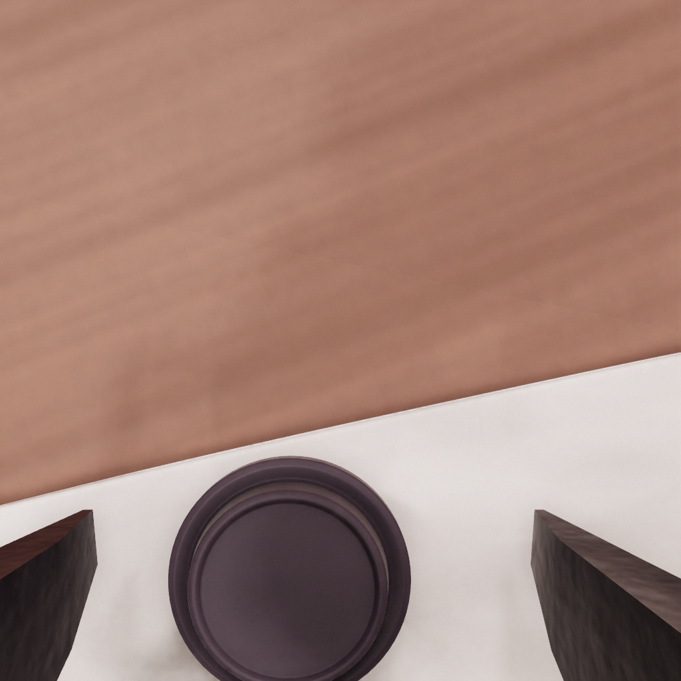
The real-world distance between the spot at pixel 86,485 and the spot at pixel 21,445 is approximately 0.016 m.
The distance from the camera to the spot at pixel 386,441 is 0.159 m.
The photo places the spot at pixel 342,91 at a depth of 0.164 m.
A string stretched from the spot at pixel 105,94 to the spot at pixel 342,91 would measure 0.049 m.
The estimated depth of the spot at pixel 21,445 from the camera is 0.162 m.
